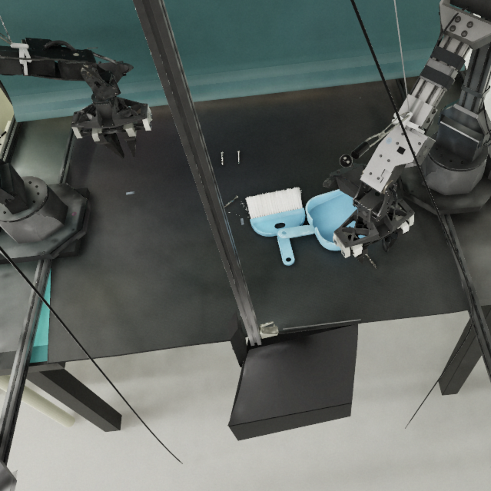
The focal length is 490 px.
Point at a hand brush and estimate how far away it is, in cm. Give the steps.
Position in the image: (284, 200)
Opposite edges: (258, 233), (302, 223)
Span in the image = sqrt((302 - 258)**2 + (233 - 223)**2) = 45 px
Real span ~ 9.9 cm
Depth = focal length * real span / span in the image = 490 * 9.9 / 45 = 107.8 cm
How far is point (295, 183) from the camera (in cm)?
114.7
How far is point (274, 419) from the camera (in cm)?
89.7
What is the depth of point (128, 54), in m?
1.227
